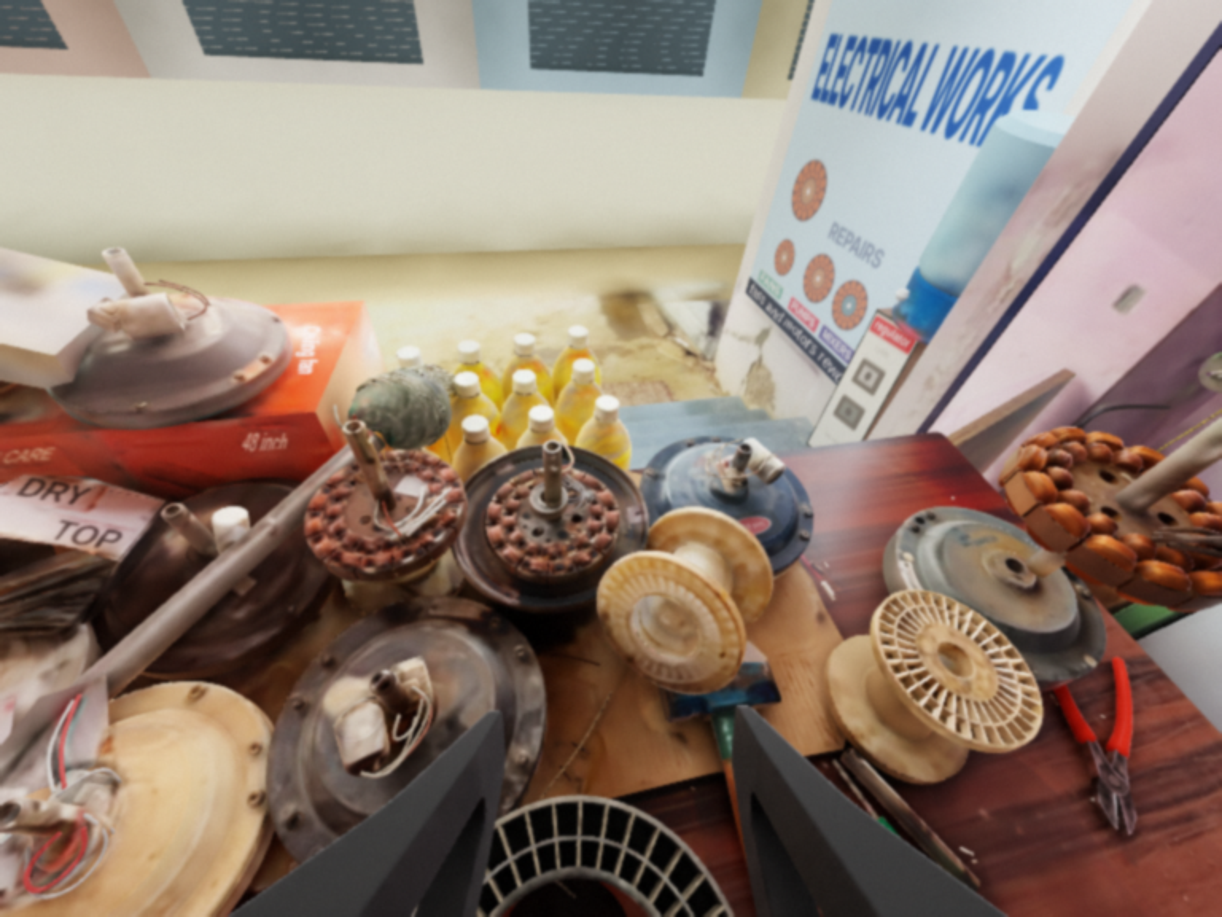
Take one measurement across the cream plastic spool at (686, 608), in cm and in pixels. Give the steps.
True size: about 15.0 cm
Endpoints: (630, 665), (757, 538)
Size in pixels = sqrt((757 - 630)^2 + (665 - 538)^2) = 180 px
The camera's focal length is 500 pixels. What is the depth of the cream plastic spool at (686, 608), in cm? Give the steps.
Depth = focal length * true size / size in pixels = 500 * 15.0 / 180 = 41.7 cm
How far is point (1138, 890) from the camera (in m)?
0.375
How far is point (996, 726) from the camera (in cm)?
35.2
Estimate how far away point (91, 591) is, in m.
0.392
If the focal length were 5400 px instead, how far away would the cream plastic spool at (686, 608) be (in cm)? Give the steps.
Depth = focal length * true size / size in pixels = 5400 * 15.0 / 180 = 450.0 cm
